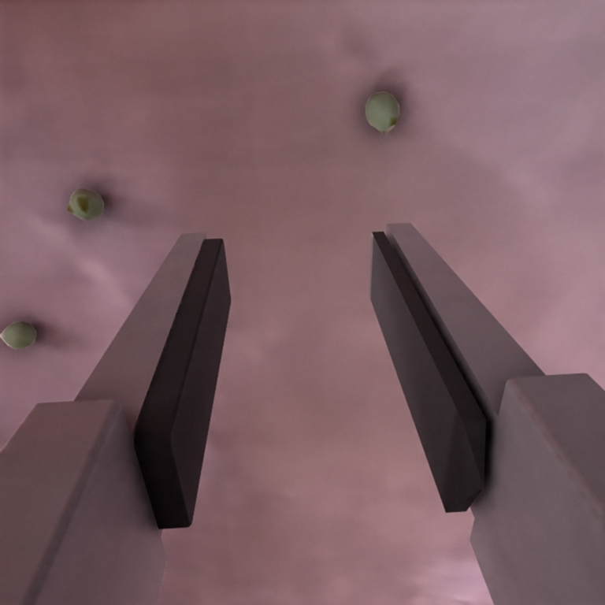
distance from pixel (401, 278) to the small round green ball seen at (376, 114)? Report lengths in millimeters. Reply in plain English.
I get 145mm.
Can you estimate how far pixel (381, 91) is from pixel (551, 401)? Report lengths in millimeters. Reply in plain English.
Straight line: 182mm.
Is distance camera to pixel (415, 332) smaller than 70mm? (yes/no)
Yes
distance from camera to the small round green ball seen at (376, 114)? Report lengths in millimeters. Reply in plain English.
Maybe 188mm.
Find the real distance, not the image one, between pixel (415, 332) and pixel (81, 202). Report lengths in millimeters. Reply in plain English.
The distance is about 181mm.
